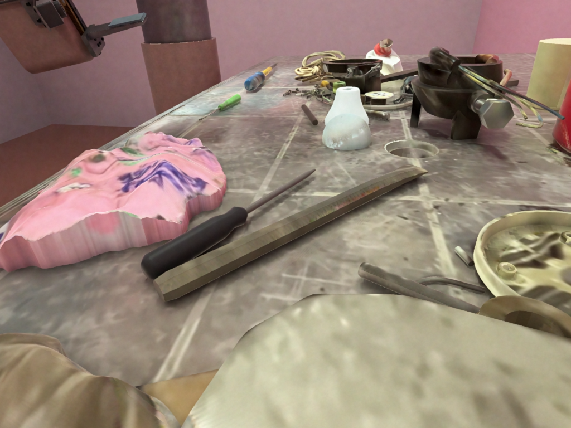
Distance from the long narrow bar seen at [168, 288] to the black handled screwdriver seen at [210, 234], in cm? A rough figure will do. Return JSON.
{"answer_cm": 5}

Need the closer of the pink patterned cloth seen at [163, 178] and the black handled screwdriver seen at [210, 234] to the camera. Return JSON.
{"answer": "black handled screwdriver"}

Looking at this photo, what's the depth of the dark brown motor seen at [469, 85], in cm? A rough figure will do. Return JSON.
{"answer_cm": 40}

For this photo, is the spot at [179, 207] or the long narrow bar seen at [168, 288] closer to the camera? Return JSON.
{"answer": "long narrow bar seen at [168, 288]"}

What's the z-distance of the spot at [198, 242] from the camera, in cm? A rough figure will do. Return JSON.
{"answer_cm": 24}

